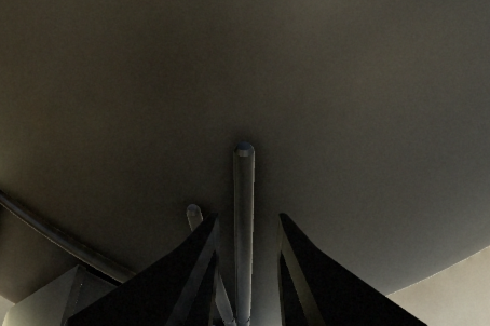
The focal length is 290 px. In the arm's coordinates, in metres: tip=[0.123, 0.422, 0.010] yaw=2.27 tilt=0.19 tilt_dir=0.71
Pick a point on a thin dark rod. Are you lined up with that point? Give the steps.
Thin dark rod: at (246, 167)
Where the gripper would land: (248, 198)
Gap right in the image ~ -0.002 m
Gap up in the image ~ 0.018 m
Image right, in the arm's axes = (cos(yaw), sin(yaw)) = (cos(2.27), sin(2.27)) = (-0.644, 0.765)
Image up, in the arm's axes = (-sin(yaw), cos(yaw)) = (-0.765, -0.644)
Move = gap right * image right + gap up * image up = -0.002 * (-0.644, 0.765) + 0.018 * (-0.765, -0.644) = (-0.012, -0.013) m
Goal = tip + move = (0.123, 0.422) + (-0.012, -0.013) = (0.111, 0.409) m
Distance to move = sqrt((-0.012)**2 + (-0.013)**2) = 0.018 m
Lined up (within 0.02 m)? 0.018 < 0.02, so yes
